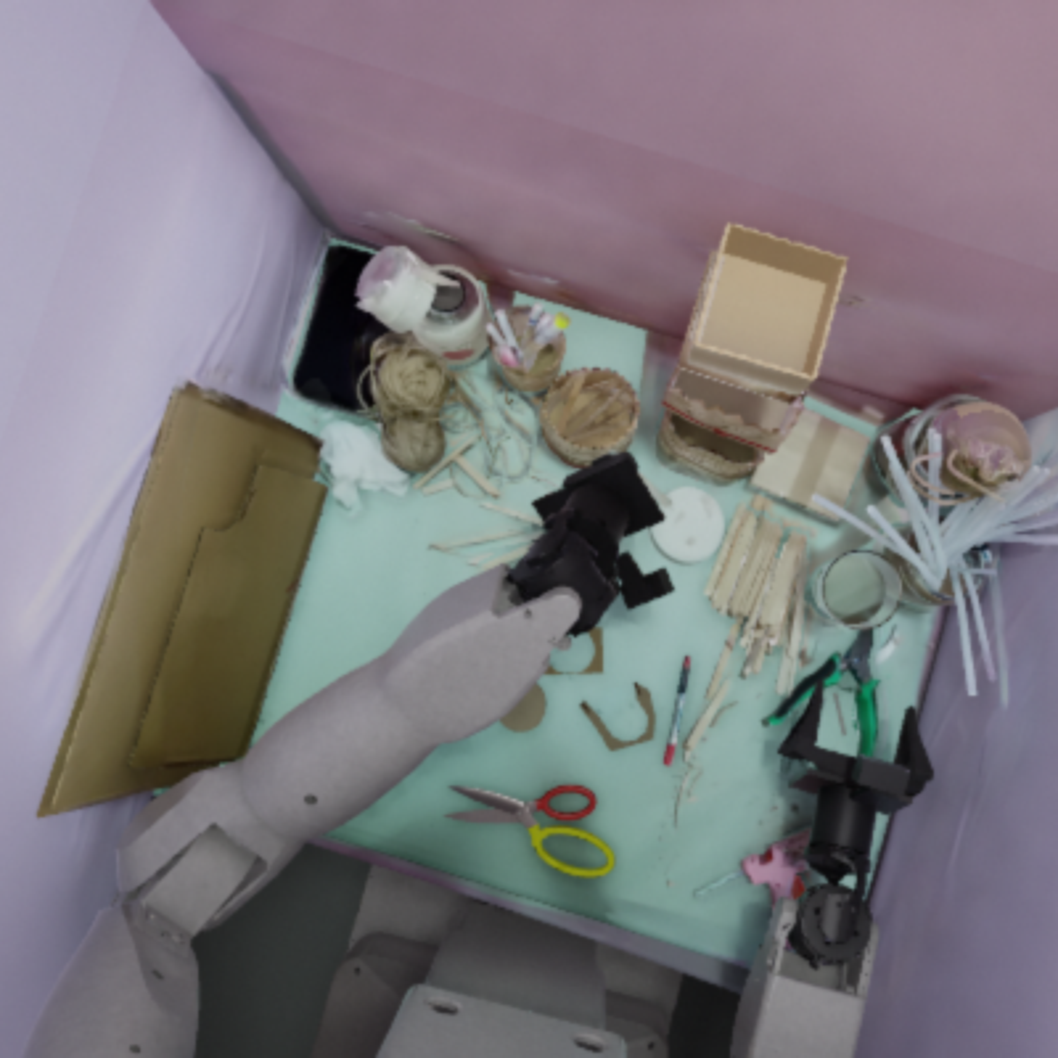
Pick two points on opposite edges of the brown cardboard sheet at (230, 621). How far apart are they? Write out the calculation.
True span ≈ 30.5 cm
Edges: (185, 766), (278, 468)
Apparent span = √((278 − 185)² + (766 − 468)²) = 312 px
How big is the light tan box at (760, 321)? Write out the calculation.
True span ≈ 12.7 cm
Edges: (741, 388), (785, 238)
Apparent span = √((785 − 741)² + (388 − 238)²) = 156 px
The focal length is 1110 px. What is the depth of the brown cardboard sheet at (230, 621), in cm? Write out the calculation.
Depth = focal length × true span / apparent span = 1110 × 30.5 / 312 = 108.5 cm
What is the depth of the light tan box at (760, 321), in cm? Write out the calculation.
Depth = focal length × true span / apparent span = 1110 × 12.7 / 156 = 90.4 cm
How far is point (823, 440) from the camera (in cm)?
123.8
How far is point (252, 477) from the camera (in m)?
1.076
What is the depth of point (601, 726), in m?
1.214
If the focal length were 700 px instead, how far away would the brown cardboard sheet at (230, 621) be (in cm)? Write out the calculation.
Depth = focal length × true span / apparent span = 700 × 30.5 / 312 = 68.4 cm
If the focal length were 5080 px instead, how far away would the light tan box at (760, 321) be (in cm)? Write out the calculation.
Depth = focal length × true span / apparent span = 5080 × 12.7 / 156 = 413.6 cm
